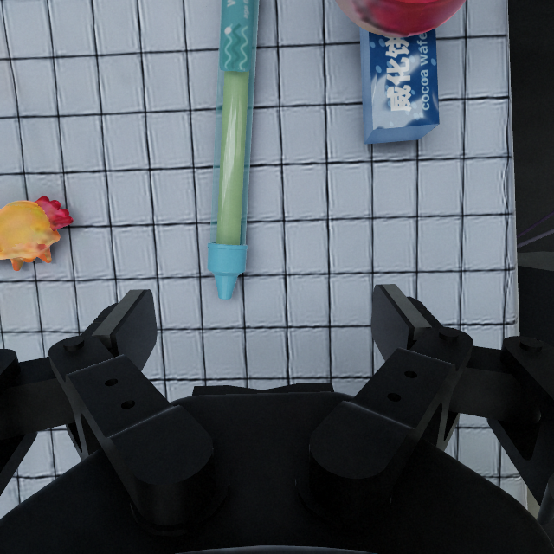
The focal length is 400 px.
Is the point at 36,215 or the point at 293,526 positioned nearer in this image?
the point at 293,526

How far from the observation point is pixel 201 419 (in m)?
0.078

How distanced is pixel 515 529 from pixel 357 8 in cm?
30.0

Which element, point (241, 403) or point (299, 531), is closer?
point (299, 531)

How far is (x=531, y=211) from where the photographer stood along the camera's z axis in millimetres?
888

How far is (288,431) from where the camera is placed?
0.243ft

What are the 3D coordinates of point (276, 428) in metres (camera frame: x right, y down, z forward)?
(0.000, 0.029, 0.075)

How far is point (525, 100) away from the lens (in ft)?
2.826

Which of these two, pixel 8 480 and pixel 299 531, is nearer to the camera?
pixel 299 531

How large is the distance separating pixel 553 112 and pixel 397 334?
3.289ft

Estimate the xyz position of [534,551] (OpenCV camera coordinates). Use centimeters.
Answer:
(3.4, 3.7, 5.3)

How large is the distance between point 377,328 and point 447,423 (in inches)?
1.83

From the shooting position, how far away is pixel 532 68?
85.3 centimetres

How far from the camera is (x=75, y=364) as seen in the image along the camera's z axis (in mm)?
94

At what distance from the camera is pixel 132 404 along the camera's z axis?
0.074m

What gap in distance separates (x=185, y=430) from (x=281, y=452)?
1.8 cm

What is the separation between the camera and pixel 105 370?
0.083 metres
